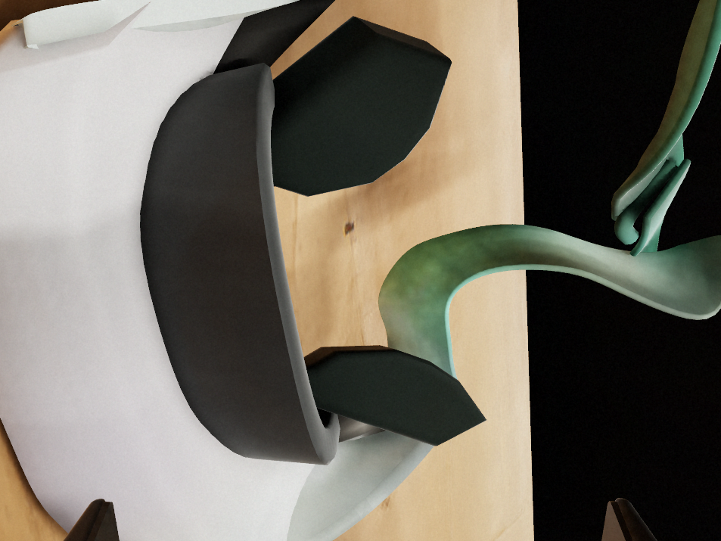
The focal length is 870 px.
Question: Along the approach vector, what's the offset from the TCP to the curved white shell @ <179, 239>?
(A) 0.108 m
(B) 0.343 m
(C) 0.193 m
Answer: (A)

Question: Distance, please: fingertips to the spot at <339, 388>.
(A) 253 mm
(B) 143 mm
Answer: (B)

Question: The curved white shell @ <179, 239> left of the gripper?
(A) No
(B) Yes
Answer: (B)

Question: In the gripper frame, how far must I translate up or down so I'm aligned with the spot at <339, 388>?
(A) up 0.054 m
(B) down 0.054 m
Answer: (B)

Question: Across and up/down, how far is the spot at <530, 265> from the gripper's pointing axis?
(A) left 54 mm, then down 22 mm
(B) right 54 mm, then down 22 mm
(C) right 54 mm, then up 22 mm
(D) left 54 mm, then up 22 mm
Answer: (B)

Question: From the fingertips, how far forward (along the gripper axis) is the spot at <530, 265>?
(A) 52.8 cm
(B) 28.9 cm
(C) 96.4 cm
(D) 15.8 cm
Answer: (D)

